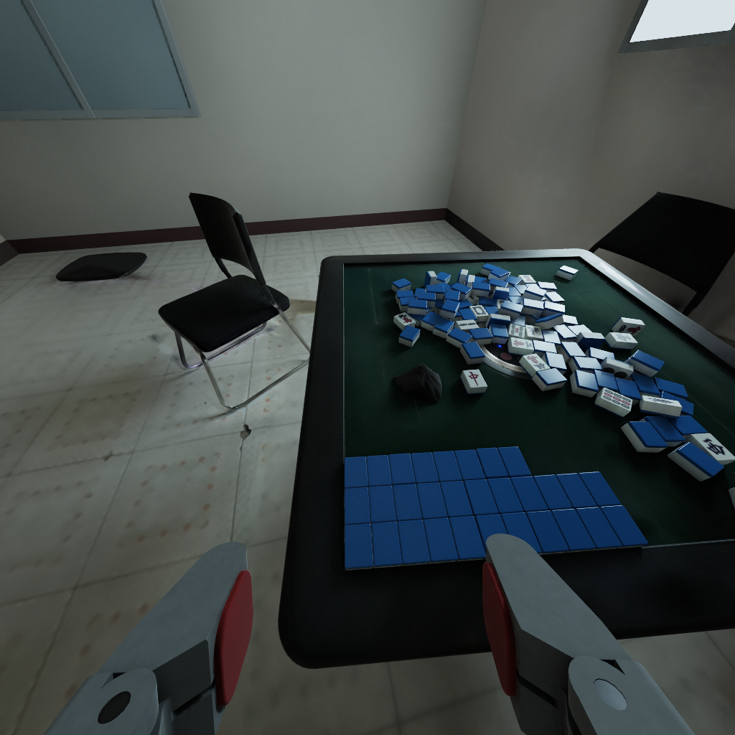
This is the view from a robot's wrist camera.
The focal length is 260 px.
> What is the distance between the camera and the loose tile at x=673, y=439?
~423 mm
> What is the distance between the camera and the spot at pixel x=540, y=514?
~350 mm
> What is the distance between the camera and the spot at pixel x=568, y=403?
~499 mm
